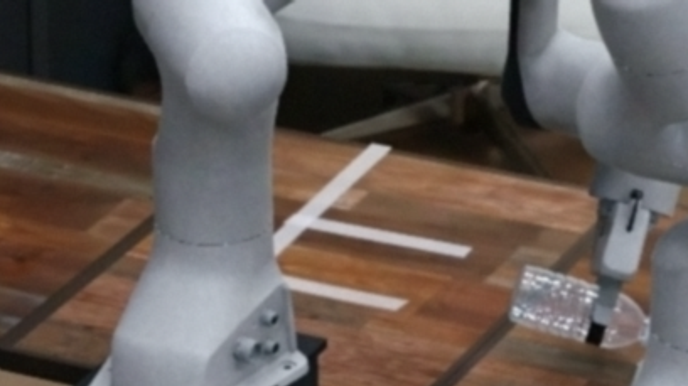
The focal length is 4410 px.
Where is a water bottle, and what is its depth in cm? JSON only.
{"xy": [548, 304], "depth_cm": 439.6}
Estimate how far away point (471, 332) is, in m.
4.529
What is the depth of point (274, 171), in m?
4.866
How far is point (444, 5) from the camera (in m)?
5.964
